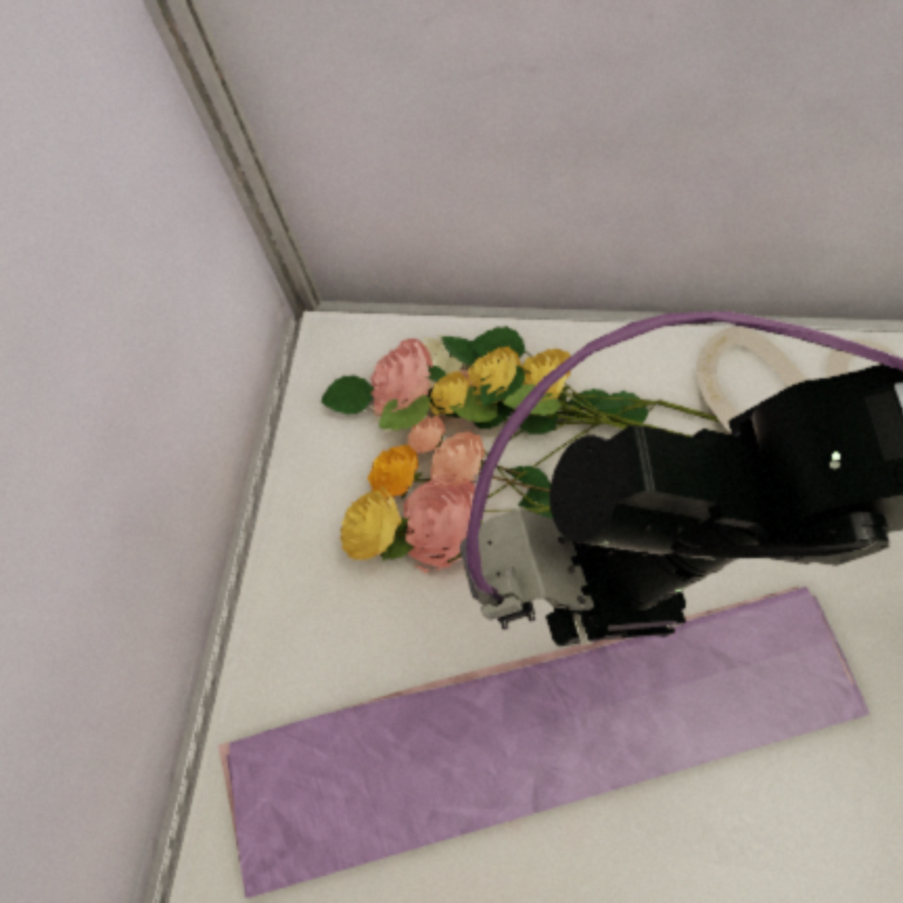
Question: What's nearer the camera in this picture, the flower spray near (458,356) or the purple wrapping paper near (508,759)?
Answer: the purple wrapping paper

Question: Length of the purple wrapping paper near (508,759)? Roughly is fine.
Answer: 55 centimeters

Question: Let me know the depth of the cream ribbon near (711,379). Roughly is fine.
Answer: 83 centimeters

